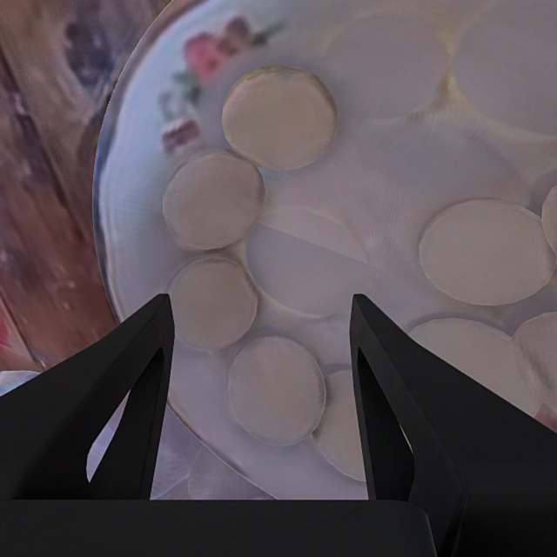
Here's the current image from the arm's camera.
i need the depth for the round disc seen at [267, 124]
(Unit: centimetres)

17.7

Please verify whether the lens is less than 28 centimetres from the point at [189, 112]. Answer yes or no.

yes

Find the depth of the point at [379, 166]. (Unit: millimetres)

185

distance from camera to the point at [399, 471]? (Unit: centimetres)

11.9

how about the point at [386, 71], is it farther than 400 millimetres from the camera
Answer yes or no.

no

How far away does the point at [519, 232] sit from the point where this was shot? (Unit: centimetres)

17.0

